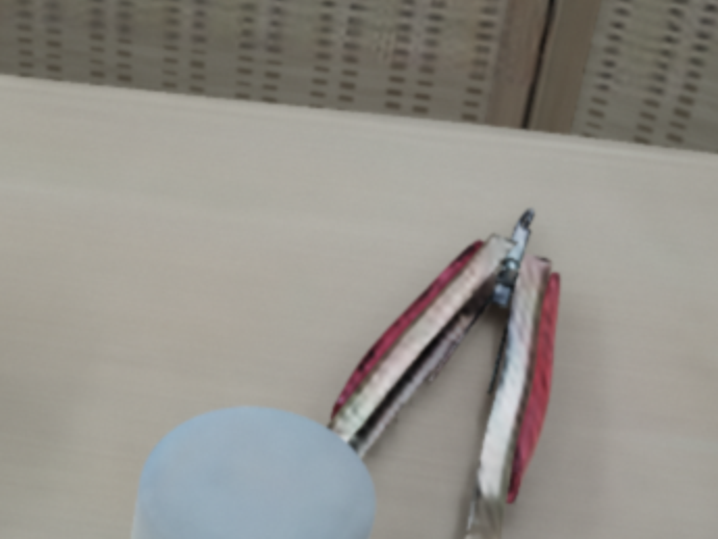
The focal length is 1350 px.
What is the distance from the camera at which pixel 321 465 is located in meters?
0.184

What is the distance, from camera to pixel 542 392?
40.6cm

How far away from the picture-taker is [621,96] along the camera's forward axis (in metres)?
1.082

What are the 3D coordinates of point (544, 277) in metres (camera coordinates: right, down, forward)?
(0.061, 0.003, 0.457)

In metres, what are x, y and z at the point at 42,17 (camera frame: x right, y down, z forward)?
(-0.266, -0.212, 1.115)

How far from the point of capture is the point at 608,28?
1057 mm

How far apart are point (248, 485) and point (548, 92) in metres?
0.954

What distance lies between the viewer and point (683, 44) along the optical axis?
103.9 centimetres

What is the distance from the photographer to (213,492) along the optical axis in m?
0.177

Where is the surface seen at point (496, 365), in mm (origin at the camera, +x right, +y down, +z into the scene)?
(42, 29, 425)

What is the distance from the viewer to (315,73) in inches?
44.16

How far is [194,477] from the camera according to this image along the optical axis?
0.179m

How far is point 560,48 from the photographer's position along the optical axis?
107.8 centimetres
